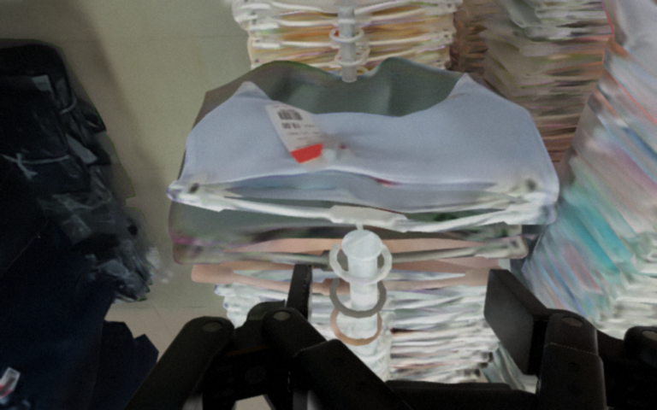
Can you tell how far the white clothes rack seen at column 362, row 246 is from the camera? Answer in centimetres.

I'd say 26.2cm.

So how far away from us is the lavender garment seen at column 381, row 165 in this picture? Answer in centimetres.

Roughly 34.1cm.

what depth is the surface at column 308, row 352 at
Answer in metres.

Maybe 0.095m.

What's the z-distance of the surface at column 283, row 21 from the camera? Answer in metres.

Around 0.534m.

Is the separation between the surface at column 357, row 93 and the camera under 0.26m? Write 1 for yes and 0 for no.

0

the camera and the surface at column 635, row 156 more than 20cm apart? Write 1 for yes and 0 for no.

1

